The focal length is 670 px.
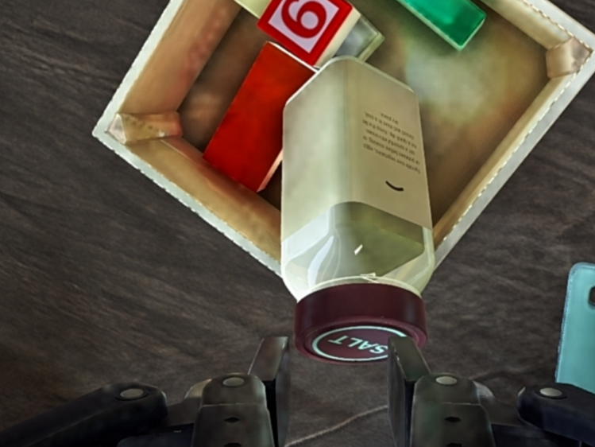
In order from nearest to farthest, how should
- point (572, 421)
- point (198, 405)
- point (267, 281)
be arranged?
point (572, 421) → point (198, 405) → point (267, 281)

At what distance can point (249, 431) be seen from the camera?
0.10 meters

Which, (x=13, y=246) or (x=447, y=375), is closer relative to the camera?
(x=447, y=375)

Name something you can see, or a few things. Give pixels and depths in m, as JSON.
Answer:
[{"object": "number block", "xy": [307, 12], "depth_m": 0.237}, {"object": "green block", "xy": [465, 23], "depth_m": 0.246}, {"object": "spice jar", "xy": [348, 192], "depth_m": 0.217}, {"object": "light teal utensil", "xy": [589, 325], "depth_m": 0.229}]

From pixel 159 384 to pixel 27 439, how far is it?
0.789ft

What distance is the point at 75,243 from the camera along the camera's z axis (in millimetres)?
337

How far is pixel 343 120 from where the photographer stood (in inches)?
9.13

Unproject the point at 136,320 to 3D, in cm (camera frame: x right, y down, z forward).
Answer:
(-8.0, 4.8, 33.7)

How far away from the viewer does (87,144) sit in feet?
1.07

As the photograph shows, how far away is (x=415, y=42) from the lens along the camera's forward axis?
280mm

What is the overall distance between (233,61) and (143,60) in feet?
0.19

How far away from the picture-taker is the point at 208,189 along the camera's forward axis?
0.889 feet

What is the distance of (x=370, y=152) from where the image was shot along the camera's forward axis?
22.9cm

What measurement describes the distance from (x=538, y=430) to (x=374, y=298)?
0.09 m

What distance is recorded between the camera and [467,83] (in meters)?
0.28

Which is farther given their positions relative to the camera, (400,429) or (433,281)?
(433,281)

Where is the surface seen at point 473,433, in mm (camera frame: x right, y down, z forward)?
(25, 30, 94)

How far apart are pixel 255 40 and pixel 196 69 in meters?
0.03
